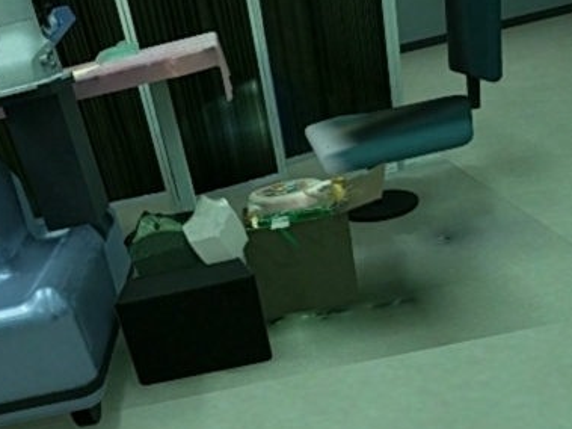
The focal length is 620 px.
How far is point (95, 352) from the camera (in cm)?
137.4
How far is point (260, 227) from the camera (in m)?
1.651
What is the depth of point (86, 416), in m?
1.444
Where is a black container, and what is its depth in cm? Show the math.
Location: (201, 281)
Edge pixels: (169, 214), (202, 374)
Size in the image = √((202 - 169)² + (374 - 214)²) = 163 px
True size ≈ 43.7 cm
Depth = focal length × true size / size in the image = 620 × 43.7 / 163 = 166.2 cm
